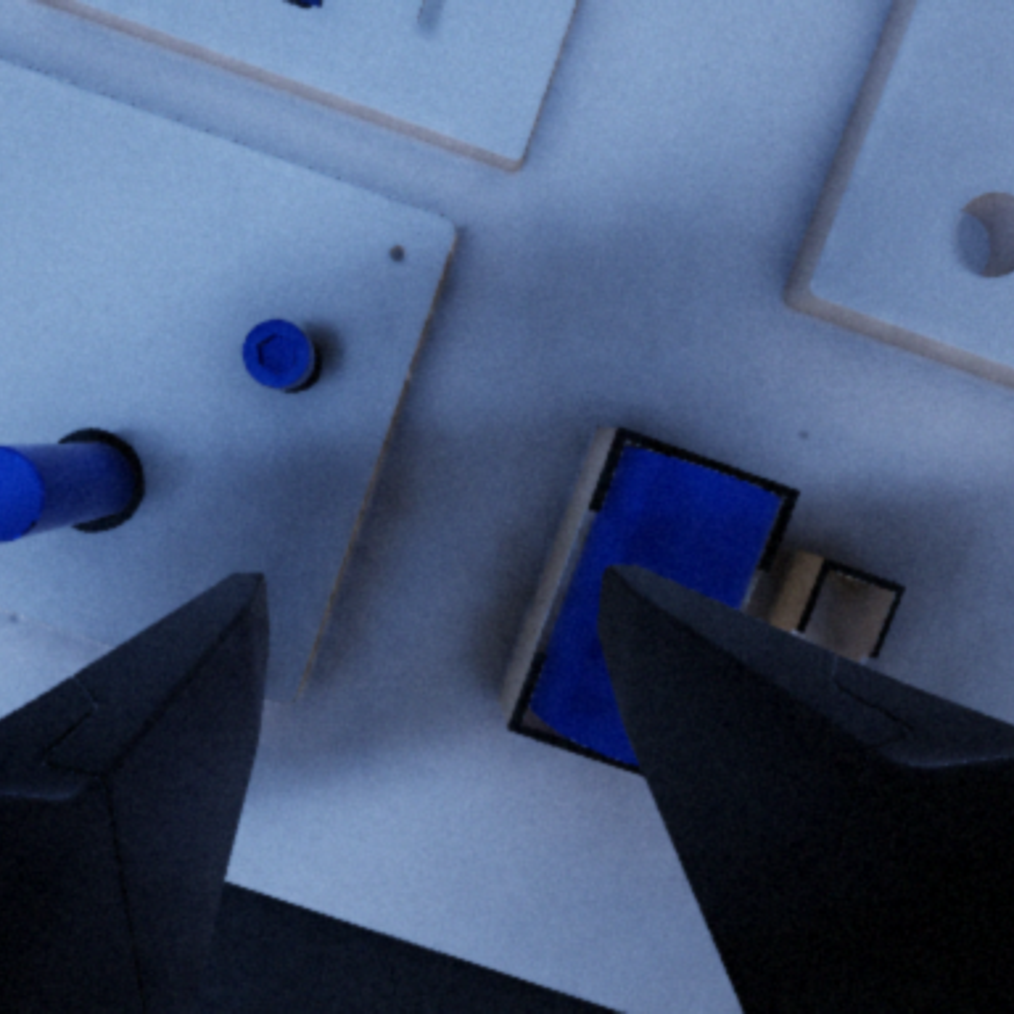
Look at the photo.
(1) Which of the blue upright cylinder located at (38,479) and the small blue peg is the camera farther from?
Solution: The small blue peg.
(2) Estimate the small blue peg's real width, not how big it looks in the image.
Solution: Roughly 1.3 cm.
